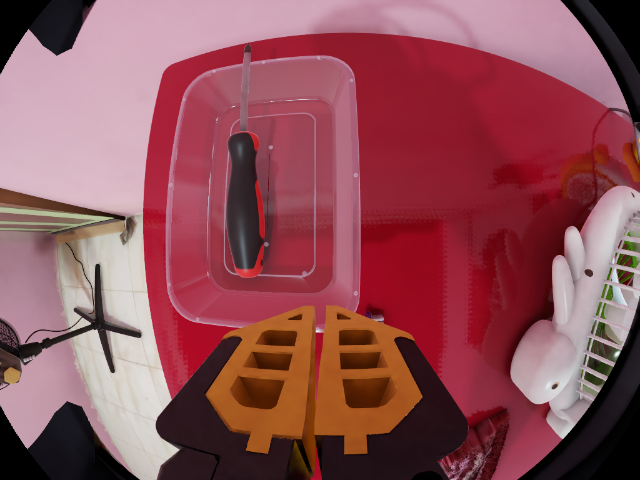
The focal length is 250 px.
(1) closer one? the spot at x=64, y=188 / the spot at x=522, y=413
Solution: spot at x=522, y=413
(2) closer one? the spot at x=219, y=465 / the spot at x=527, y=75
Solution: spot at x=219, y=465
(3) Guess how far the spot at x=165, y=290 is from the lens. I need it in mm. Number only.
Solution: 175
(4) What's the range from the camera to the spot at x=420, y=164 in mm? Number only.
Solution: 165
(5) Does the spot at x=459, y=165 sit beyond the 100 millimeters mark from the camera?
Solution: Yes
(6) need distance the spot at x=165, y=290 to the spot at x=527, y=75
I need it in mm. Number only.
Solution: 414
